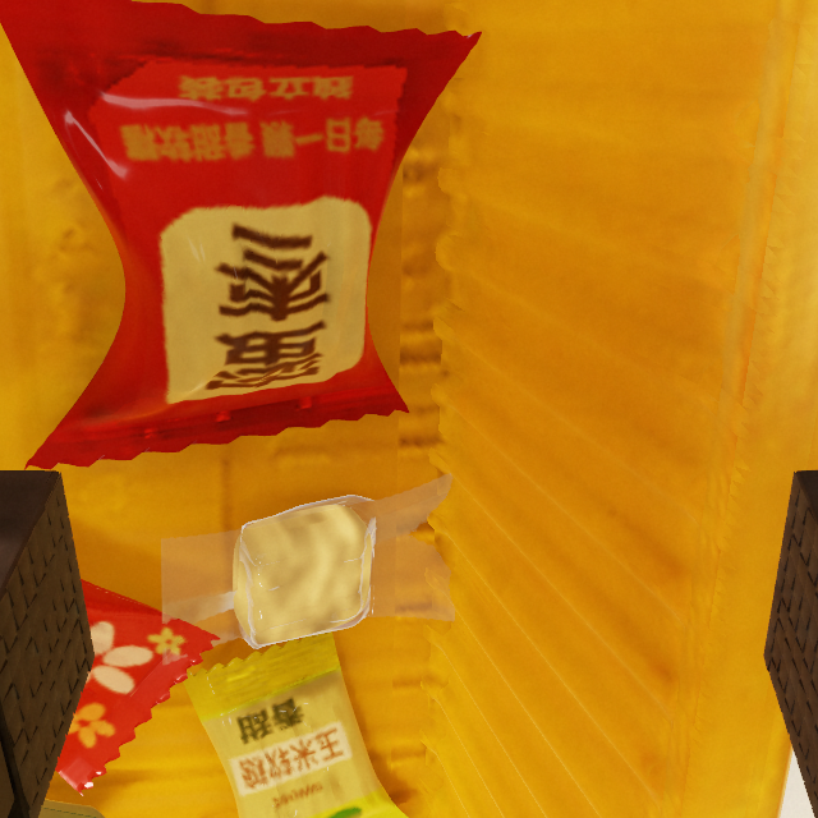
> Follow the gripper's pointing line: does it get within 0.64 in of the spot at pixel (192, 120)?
Nope.
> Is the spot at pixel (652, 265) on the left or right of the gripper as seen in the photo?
right
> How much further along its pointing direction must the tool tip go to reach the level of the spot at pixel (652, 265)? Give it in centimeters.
5.3
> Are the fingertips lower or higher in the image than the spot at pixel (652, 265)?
Lower.
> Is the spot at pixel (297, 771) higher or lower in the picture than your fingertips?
Lower.
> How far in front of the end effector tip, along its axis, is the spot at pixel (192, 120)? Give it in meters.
0.064
